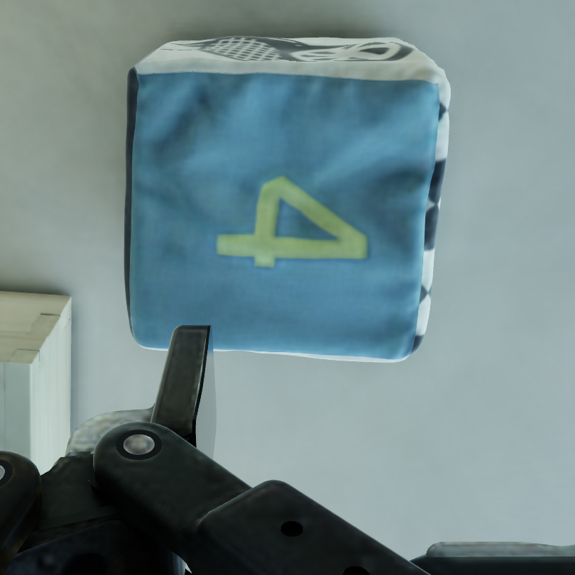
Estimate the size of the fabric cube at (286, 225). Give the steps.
Real span ~ 9.0 cm
Opposite edges: (284, 354), (289, 38)
Apparent span = sqrt((289 - 284)**2 + (354 - 38)**2) = 316 px
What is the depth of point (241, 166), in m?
0.211
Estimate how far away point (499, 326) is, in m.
0.311
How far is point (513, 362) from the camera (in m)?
0.315
